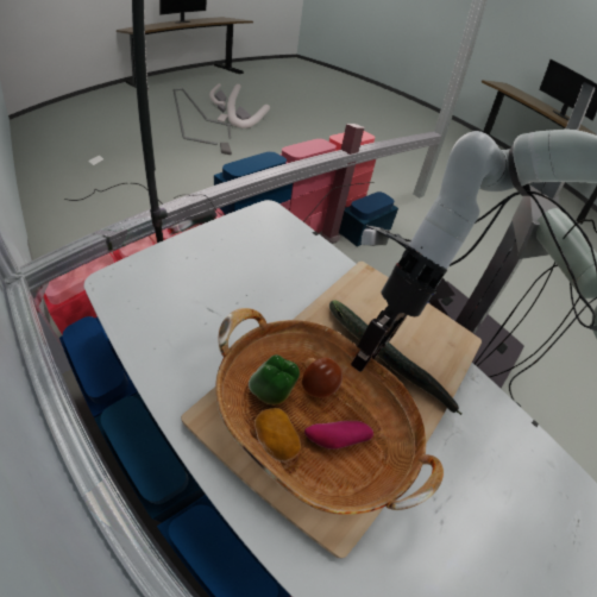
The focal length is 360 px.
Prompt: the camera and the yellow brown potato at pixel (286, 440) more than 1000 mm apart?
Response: No.

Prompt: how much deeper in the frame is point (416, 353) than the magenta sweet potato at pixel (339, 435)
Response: 179 mm.

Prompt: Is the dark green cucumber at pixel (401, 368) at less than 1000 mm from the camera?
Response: Yes.

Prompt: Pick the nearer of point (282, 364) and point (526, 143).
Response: Point (526, 143).

